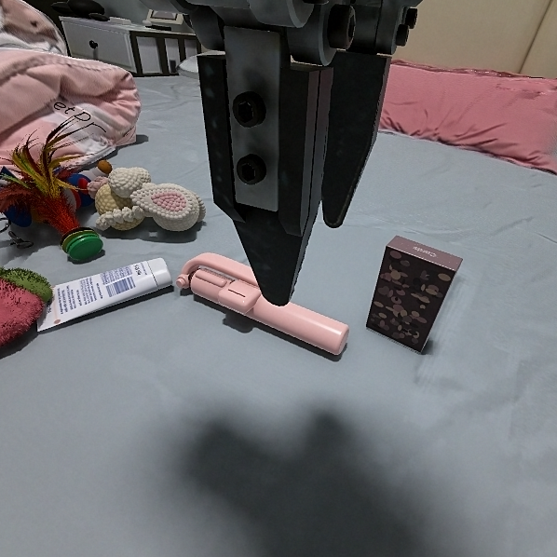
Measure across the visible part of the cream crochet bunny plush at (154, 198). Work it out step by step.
Physical span ≈ 13.1 cm
Endpoints: (91, 198), (201, 199)
Apparent span = √((201 − 91)² + (199 − 198)²) = 110 px
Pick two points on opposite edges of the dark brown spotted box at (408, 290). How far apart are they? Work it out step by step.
Physical span ≈ 5.5 cm
Endpoints: (378, 277), (442, 306)
Apparent span = √((442 − 378)² + (306 − 277)²) = 70 px
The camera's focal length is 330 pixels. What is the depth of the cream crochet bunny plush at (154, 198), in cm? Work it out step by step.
Distance = focal length × physical span / apparent span = 330 × 13.1 / 110 = 39.3 cm
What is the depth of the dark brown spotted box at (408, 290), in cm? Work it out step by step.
Distance = focal length × physical span / apparent span = 330 × 5.5 / 70 = 25.9 cm
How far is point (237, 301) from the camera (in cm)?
27.3
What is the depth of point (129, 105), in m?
0.618
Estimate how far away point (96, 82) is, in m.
0.563
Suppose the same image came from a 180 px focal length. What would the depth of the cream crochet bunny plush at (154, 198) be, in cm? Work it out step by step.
Distance = focal length × physical span / apparent span = 180 × 13.1 / 110 = 21.4 cm
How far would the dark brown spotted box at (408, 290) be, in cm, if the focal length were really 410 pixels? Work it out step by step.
Distance = focal length × physical span / apparent span = 410 × 5.5 / 70 = 32.2 cm
